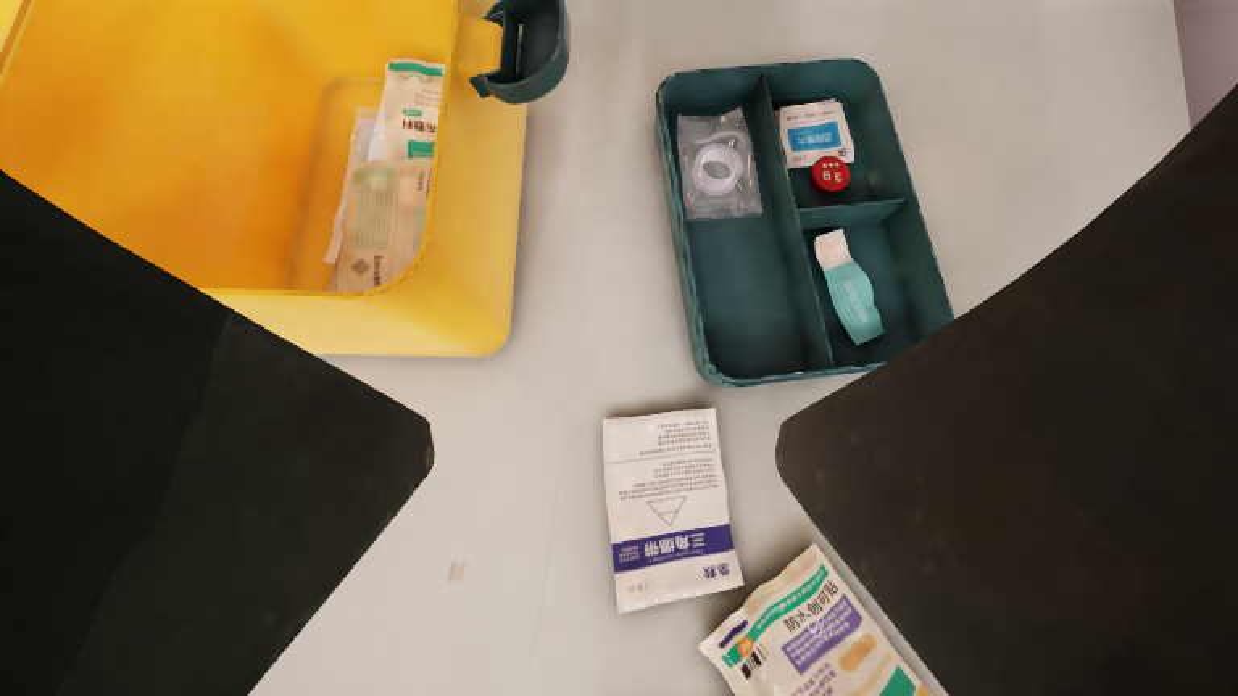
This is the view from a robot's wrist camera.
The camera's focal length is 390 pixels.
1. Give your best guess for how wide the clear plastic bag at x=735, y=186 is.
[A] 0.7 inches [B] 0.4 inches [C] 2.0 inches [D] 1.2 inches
[C]
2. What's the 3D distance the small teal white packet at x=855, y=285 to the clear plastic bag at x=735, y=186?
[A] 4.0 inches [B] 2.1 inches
[A]
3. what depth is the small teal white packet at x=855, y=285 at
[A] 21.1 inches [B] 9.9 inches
[B]
